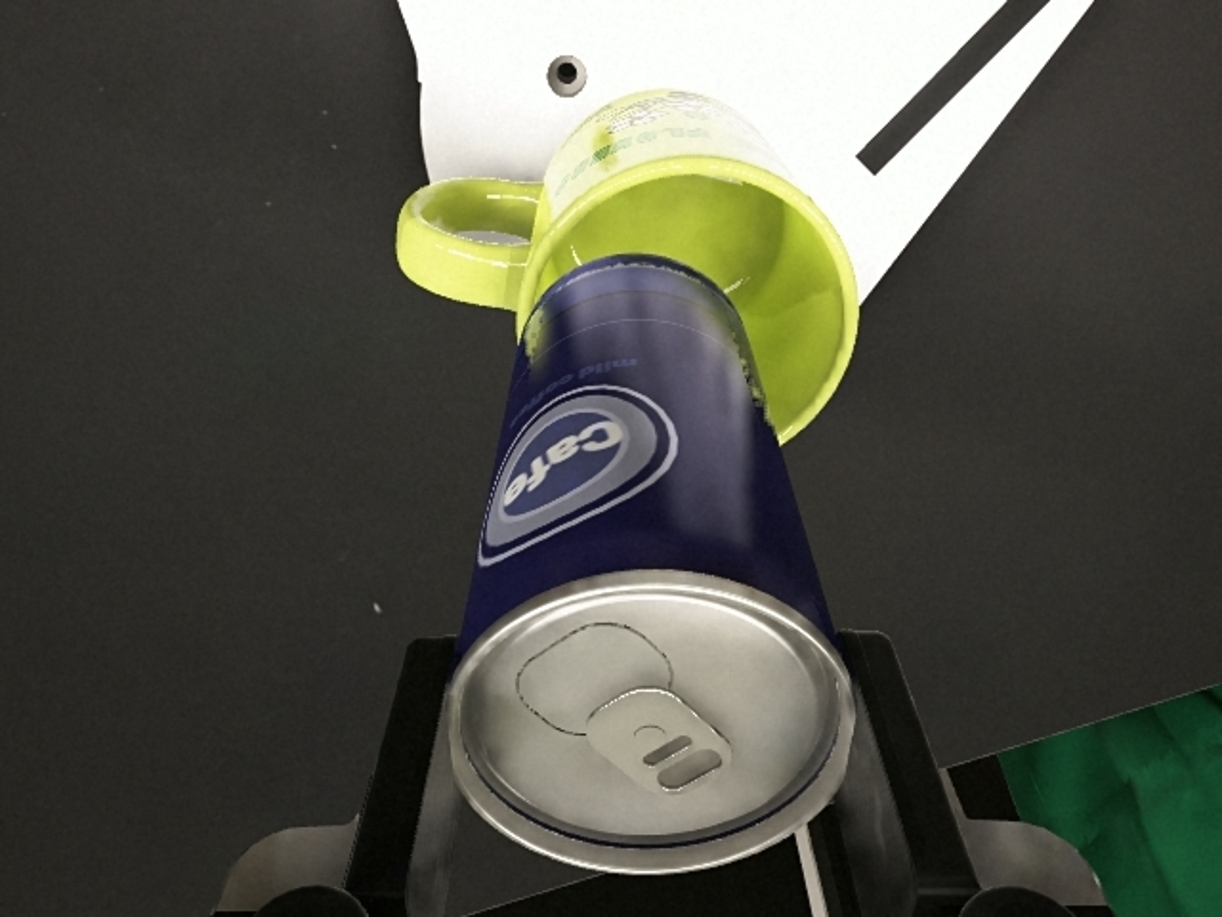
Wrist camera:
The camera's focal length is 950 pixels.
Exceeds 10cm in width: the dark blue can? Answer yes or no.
No.
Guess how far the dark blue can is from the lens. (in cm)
~10.8cm.
